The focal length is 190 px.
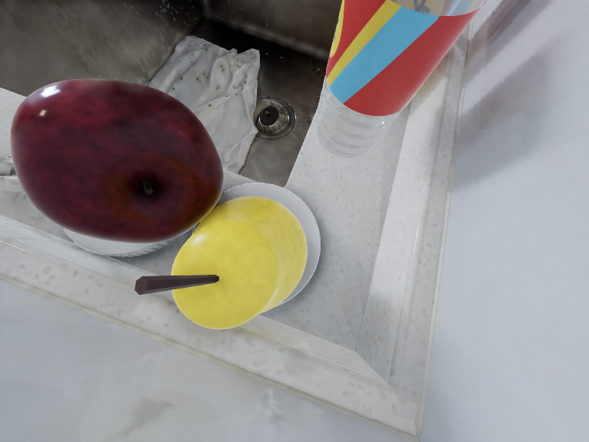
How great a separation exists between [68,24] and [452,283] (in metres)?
0.552

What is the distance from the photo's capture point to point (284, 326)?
0.410 ft

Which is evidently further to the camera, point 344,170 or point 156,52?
point 156,52

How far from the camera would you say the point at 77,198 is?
0.224 ft

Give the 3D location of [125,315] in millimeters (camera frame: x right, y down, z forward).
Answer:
(-76, 42, 87)

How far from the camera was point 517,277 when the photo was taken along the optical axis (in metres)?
0.070

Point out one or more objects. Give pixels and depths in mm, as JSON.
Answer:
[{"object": "sink strainer basket", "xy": [264, 124], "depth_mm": 432}, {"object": "red apple", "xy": [152, 179], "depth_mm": 85}, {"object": "pear", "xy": [227, 280], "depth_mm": 56}, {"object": "water bottle", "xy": [361, 107], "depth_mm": 114}]

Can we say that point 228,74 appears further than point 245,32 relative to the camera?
No

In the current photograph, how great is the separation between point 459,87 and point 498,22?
0.136ft

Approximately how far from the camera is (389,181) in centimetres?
16.8

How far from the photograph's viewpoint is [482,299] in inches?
3.12

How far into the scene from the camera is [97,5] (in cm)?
30.6

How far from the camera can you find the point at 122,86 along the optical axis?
71 mm

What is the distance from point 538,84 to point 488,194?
2.07 inches

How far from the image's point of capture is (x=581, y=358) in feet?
0.166

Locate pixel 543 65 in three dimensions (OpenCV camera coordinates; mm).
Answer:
(115, -72, 89)

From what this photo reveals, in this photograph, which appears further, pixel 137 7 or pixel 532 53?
pixel 137 7

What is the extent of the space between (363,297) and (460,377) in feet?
0.216
